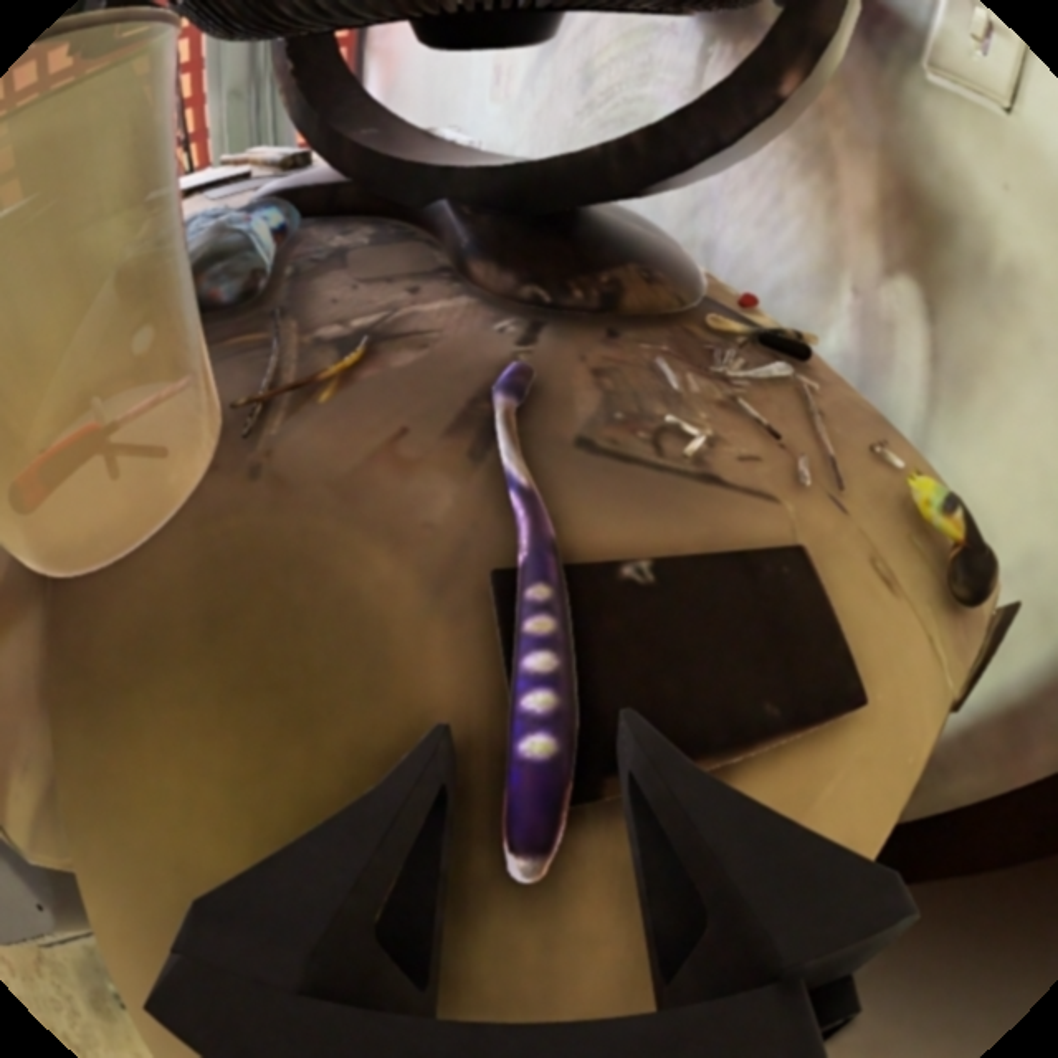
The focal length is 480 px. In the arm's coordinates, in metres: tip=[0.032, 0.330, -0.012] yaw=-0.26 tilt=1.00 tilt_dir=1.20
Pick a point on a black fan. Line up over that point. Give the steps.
Black fan: at (544, 252)
Going straight down, the gripper lands at: (531, 742)
Offset right in the image ≈ 0.014 m
Offset up in the image ≈ 0.249 m
Image right, in the arm's axes = (cos(yaw), sin(yaw)) = (cos(-0.26), sin(-0.26)) = (0.966, -0.257)
Image up, in the arm's axes = (-sin(yaw), cos(yaw)) = (0.257, 0.966)
Move = offset right · image right + offset up · image up = 0.014 · (0.966, -0.257) + 0.249 · (0.257, 0.966) = (0.078, 0.237) m
Target = tip + move = (0.032, 0.330) + (0.078, 0.237) = (0.110, 0.567) m
Distance to move = √(0.078² + 0.237²) = 0.250 m
Lined up before the move (within 0.02 m)? 0.250 ≥ 0.02, so no
